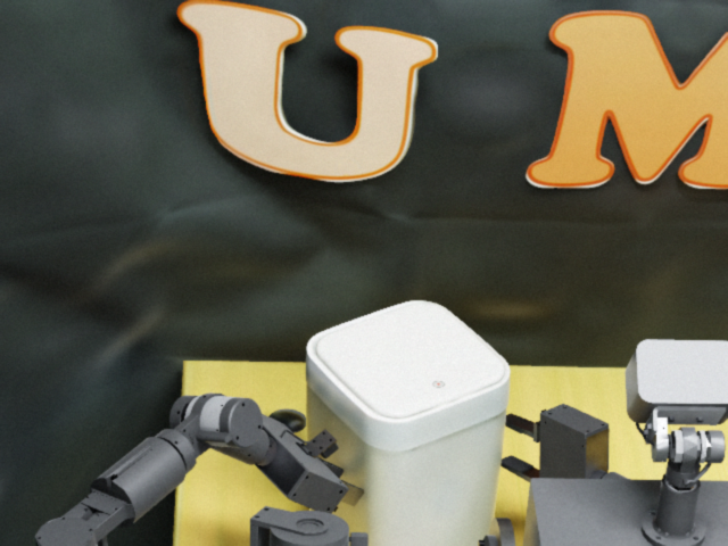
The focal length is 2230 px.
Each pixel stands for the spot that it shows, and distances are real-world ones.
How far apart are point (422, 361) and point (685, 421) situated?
0.649 meters

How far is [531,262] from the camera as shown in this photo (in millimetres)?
3226

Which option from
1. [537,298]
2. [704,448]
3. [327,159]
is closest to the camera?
[704,448]

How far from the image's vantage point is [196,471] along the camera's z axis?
318.2 cm

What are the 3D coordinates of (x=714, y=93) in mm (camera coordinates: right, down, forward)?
(474, -242, 3005)

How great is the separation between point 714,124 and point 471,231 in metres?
0.383

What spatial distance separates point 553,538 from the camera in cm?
232.6

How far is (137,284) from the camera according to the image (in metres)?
3.232

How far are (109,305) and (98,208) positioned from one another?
8.75 inches

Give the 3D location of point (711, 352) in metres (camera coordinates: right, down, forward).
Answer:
(0.357, 0.081, 2.285)

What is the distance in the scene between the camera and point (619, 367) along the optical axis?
11.275 feet

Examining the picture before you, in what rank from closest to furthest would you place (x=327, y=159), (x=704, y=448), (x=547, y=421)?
1. (x=704, y=448)
2. (x=547, y=421)
3. (x=327, y=159)

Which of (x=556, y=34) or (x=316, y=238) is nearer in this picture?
(x=556, y=34)

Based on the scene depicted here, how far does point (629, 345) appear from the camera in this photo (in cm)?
338.9

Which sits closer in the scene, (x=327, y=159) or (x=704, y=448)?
(x=704, y=448)

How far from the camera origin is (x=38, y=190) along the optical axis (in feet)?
9.875

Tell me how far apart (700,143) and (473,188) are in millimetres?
318

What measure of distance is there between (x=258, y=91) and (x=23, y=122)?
12.43 inches

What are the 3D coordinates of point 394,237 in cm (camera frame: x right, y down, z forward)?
(4.3, -5.1, 317.0)

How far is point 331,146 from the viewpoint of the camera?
119.93 inches

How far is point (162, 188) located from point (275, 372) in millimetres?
428

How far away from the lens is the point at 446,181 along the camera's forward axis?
121.40 inches

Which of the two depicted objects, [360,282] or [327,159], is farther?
[360,282]
